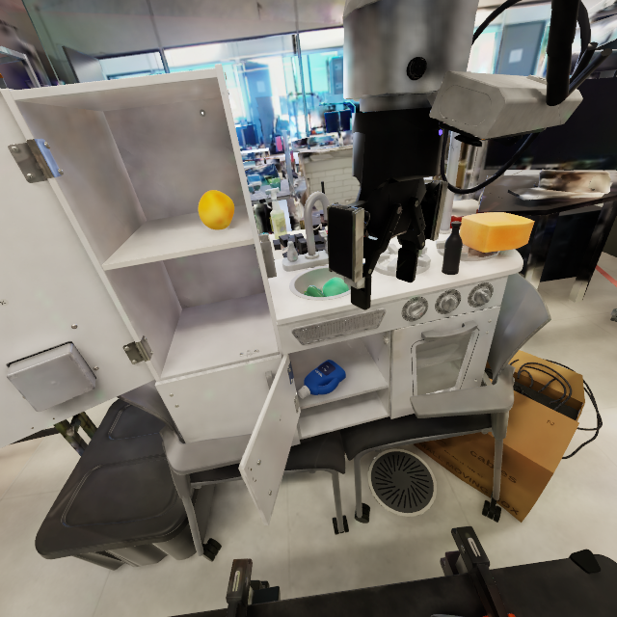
> Depth estimate for the blue detergent bottle at (325, 373), please. [millimetres] Leave out the unit.
751
> The tap spout at (310, 200) is further than the open cabinet door at (278, 426) by how much? [millimetres] Leave out the unit.
135
> Find the depth of the black bottle at (452, 268). [millimetres] Leave out the unit.
620
> Camera distance of the orange sponge block at (501, 231)? [millimetres] Leave out the unit.
619
> What's the z-distance of the spot at pixel (52, 482) from the camera? [millimetres] Leave out the unit.
1295
> Kindly provide the distance between the spot at pixel (375, 459) and the black bottle at (452, 268). [millimetres] Leave out the unit.
912
